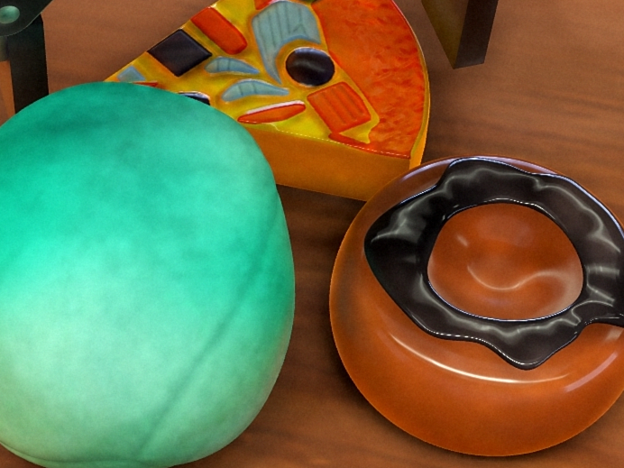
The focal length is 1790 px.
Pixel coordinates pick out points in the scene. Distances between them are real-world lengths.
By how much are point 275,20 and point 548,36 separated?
6.7 cm

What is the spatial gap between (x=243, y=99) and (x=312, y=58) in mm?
18

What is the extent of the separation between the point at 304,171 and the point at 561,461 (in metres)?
0.079

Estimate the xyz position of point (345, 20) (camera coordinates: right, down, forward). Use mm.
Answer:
(7, -45, 378)

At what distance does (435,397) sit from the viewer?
1.050 feet

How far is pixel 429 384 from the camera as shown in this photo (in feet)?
1.047

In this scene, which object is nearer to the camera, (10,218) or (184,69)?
(10,218)

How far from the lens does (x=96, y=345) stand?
0.285 meters

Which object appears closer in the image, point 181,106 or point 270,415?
point 181,106

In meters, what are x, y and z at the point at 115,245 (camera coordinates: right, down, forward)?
(-0.031, 0.002, 0.282)

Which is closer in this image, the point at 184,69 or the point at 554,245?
the point at 554,245

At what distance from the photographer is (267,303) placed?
0.302m

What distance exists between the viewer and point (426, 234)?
33.2 centimetres

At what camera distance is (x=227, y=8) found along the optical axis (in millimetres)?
377

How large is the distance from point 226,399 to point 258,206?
0.108 ft

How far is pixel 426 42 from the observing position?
1.305ft

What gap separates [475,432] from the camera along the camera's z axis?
0.323 metres
